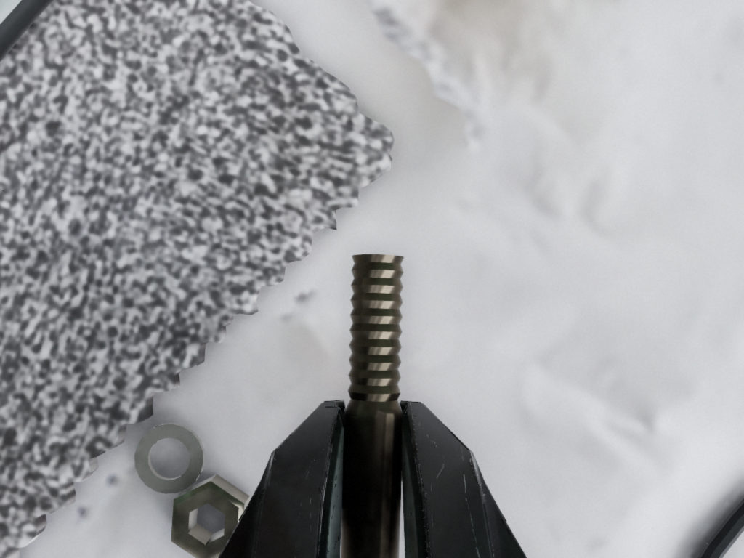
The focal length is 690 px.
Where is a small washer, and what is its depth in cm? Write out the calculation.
Location: (151, 475)
Edge pixels: (142, 480), (196, 436)
Size in the image = √((196 - 142)² + (480 - 436)²) = 70 px
Physical size ≈ 1.3 cm
Distance from the camera = focal length · physical size / size in the image = 690 · 1.3 / 70 = 12.8 cm
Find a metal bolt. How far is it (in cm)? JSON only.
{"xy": [369, 530], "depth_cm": 10.3}
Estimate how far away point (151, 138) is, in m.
0.132
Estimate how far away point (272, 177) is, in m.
0.132
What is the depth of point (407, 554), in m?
0.096
